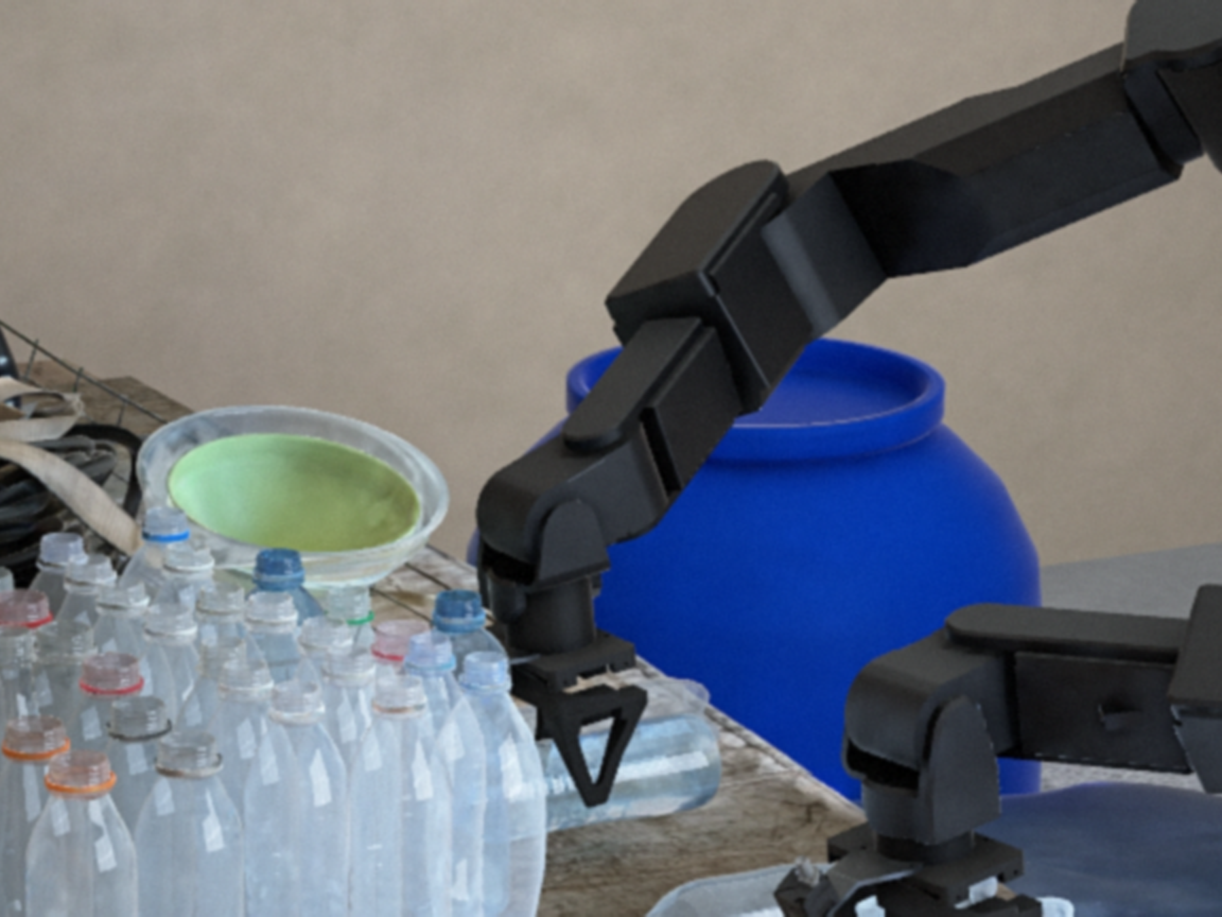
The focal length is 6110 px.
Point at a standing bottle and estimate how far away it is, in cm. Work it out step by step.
Pixel: (295, 881)
Edge pixels: (241, 798), (349, 798)
Apparent size = 349 - 241 = 108 px
Actual size: about 6.0 cm
Distance = focal length * actual size / apparent size = 6110 * 6.0 / 108 = 339.4 cm
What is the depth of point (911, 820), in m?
3.430
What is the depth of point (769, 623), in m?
5.093
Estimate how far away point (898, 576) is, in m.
5.130
